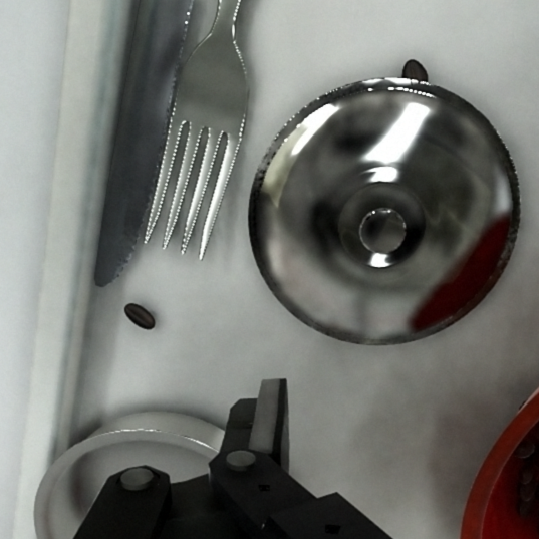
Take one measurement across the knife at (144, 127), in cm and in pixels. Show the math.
Real size ~ 1.6 cm
Edge pixels: (118, 122), (164, 131)
Apparent size = sqrt((164 - 118)**2 + (131 - 122)**2) = 47 px
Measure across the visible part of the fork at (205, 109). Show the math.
Real size ~ 2.5 cm
Edge pixels: (173, 102), (246, 118)
Apparent size = sqrt((246 - 173)**2 + (118 - 102)**2) = 75 px
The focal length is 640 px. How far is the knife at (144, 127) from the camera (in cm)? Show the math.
Depth = focal length * real size / apparent size = 640 * 1.6 / 47 = 21.8 cm
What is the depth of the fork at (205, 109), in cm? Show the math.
Depth = focal length * real size / apparent size = 640 * 2.5 / 75 = 21.3 cm
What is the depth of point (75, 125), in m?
0.20
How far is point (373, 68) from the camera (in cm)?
20.6
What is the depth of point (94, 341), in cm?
25.4
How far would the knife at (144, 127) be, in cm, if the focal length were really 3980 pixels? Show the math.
Depth = focal length * real size / apparent size = 3980 * 1.6 / 47 = 135.5 cm
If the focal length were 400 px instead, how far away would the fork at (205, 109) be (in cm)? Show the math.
Depth = focal length * real size / apparent size = 400 * 2.5 / 75 = 13.3 cm
